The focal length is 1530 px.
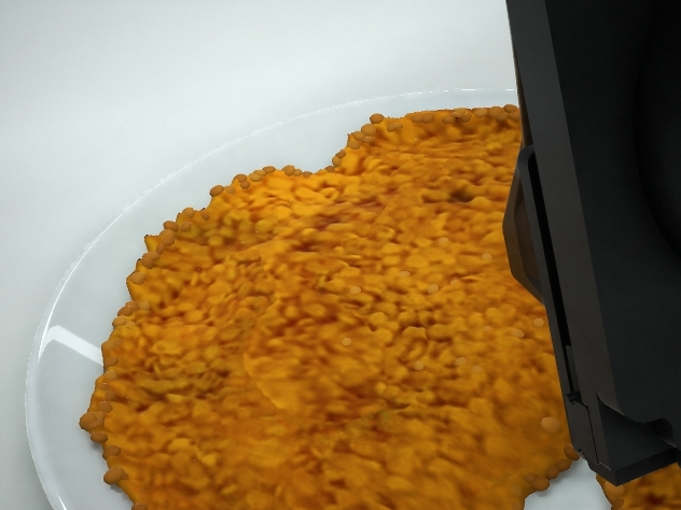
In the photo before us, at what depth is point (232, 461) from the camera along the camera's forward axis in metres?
0.303

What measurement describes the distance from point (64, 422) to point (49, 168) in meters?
0.123

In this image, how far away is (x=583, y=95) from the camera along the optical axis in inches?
7.39

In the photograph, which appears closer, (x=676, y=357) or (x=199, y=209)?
(x=676, y=357)

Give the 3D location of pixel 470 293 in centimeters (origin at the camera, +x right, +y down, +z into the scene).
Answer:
(2.9, 0.8, 33.8)

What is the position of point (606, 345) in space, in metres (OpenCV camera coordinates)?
(0.034, 0.012, 0.197)

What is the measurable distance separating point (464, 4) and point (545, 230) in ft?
0.883

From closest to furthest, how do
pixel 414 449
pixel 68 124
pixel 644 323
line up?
pixel 644 323, pixel 414 449, pixel 68 124

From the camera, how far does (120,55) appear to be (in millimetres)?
462

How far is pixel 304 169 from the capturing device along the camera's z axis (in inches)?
15.08

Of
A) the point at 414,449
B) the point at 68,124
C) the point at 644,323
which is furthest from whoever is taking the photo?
the point at 68,124

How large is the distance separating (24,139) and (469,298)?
155 millimetres

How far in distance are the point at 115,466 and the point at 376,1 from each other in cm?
22.0

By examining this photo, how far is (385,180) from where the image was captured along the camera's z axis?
0.376m

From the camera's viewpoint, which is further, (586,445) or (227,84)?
(227,84)

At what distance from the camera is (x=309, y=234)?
0.359 m

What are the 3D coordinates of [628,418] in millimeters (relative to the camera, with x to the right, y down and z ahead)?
(38, 21, 201)

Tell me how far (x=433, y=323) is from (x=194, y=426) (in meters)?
0.057

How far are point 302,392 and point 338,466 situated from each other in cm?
2.3

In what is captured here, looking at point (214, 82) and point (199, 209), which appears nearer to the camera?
point (199, 209)

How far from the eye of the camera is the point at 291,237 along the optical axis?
360 mm

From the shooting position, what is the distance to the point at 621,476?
21.6 cm

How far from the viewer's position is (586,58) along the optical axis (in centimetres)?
18.7
